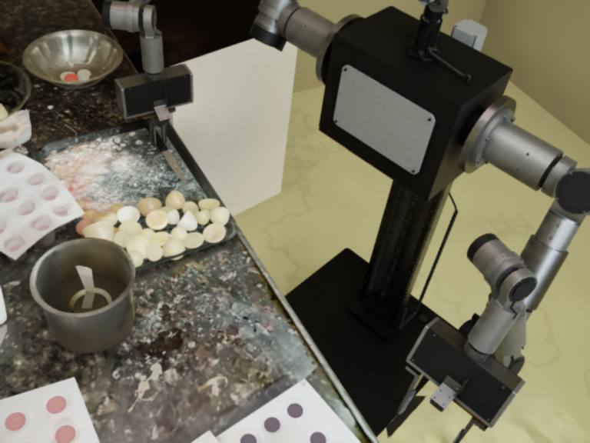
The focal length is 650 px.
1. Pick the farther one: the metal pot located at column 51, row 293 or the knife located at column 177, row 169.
Of the two, the metal pot located at column 51, row 293 and the knife located at column 177, row 169, the farther is the knife.
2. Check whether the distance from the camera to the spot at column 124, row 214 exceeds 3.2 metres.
no
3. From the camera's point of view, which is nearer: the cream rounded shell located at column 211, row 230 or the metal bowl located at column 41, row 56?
Depth-wise, of the cream rounded shell located at column 211, row 230 and the metal bowl located at column 41, row 56, the nearer is the cream rounded shell.
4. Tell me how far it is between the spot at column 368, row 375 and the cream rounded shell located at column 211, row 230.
The actual distance between the spot at column 368, row 375 and the cream rounded shell located at column 211, row 230 is close to 0.79 metres.
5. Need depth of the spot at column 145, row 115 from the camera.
Along the camera's viewing axis, the spot at column 145, row 115 is 1.42 metres out.
